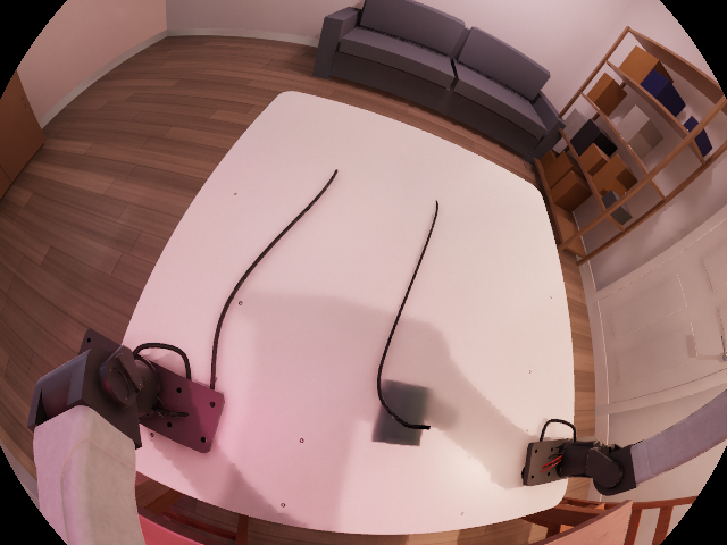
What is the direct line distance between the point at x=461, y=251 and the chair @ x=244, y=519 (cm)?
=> About 105.6 centimetres.
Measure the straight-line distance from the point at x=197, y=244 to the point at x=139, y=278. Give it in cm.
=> About 98.6 centimetres.
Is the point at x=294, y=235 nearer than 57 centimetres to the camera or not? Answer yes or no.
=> Yes.
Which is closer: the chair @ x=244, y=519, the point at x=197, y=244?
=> The point at x=197, y=244.
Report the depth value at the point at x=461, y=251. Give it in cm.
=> About 42.3 centimetres.
